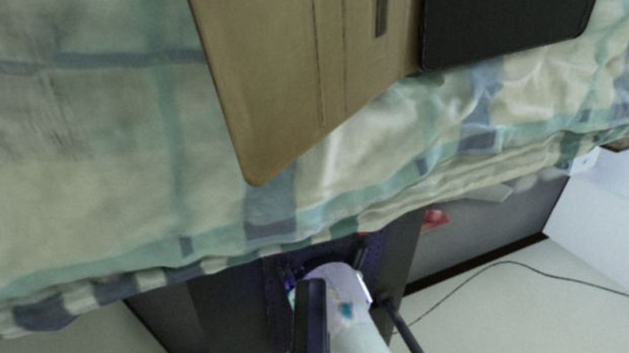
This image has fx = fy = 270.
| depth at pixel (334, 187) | 31.9cm. |
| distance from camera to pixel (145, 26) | 19.7cm. |
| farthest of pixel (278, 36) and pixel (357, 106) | Pixel (357, 106). |
